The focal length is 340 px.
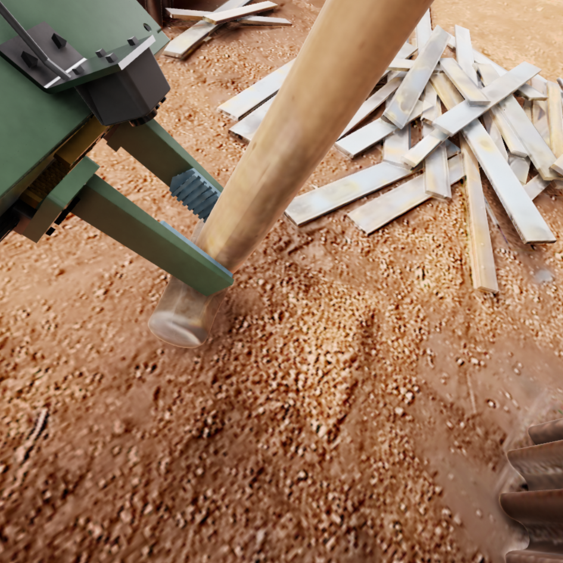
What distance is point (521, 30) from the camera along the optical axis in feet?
2.54

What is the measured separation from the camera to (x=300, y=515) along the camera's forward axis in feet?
0.66

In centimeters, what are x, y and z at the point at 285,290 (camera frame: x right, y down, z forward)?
(0.4, 0.8, 28.6)

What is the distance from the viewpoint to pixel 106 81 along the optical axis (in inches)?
4.72

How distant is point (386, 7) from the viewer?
8.8cm

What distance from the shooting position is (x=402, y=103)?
46.0 cm

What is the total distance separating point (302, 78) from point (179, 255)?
9.5 centimetres

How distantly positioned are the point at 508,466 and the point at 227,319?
229mm

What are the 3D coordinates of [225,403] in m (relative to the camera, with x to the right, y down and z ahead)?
(-0.038, 0.082, 0.227)

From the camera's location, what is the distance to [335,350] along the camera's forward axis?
0.862 feet

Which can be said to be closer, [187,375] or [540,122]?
[187,375]

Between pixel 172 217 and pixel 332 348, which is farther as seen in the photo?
pixel 172 217

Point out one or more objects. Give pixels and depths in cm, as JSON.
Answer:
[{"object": "stained flat bar", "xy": [474, 96], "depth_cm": 47.4}, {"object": "narrow bar", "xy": [252, 9], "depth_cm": 57.9}, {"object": "flat metal bar", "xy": [425, 59], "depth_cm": 52.8}]

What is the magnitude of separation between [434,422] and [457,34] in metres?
0.77

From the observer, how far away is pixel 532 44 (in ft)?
2.42

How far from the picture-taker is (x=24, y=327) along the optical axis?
0.23m

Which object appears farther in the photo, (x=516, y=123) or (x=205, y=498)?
(x=516, y=123)

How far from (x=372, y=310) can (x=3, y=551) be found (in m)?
0.27
